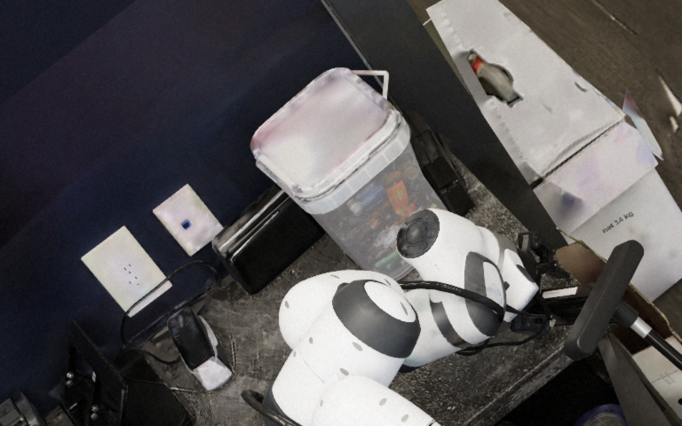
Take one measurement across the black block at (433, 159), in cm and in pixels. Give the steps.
True size ≈ 8.9 cm
Edge pixels: (419, 136), (449, 185)
Apparent size = √((449 − 419)² + (185 − 136)²) = 57 px
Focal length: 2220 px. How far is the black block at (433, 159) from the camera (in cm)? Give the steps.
Distance from the camera = focal length × true size / apparent size = 2220 × 8.9 / 57 = 346.6 cm
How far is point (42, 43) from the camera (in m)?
3.252
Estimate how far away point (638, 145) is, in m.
4.095
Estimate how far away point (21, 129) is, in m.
3.305
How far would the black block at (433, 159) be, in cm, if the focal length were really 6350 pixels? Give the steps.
Distance from the camera = focal length × true size / apparent size = 6350 × 8.9 / 57 = 991.5 cm
